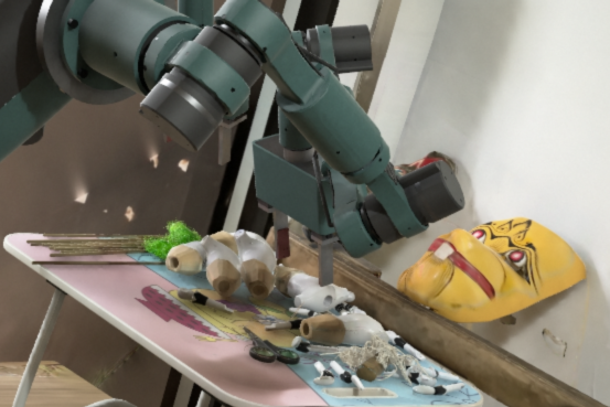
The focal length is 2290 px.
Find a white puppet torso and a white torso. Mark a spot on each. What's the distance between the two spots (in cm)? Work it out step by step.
White puppet torso: at (334, 335), depth ≈ 284.6 cm
White torso: at (255, 279), depth ≈ 296.5 cm
Offset in the image plane ≈ 12.0 cm
Depth offset = 296.5 - 284.6 = 11.9 cm
Distance = √(offset in the image plane² + depth offset²) = √(12.0² + 11.9²) = 16.9 cm
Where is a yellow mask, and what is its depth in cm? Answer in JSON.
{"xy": [464, 275], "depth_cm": 295.1}
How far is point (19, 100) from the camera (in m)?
2.475
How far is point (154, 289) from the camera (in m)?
2.927
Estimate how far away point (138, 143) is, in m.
3.393
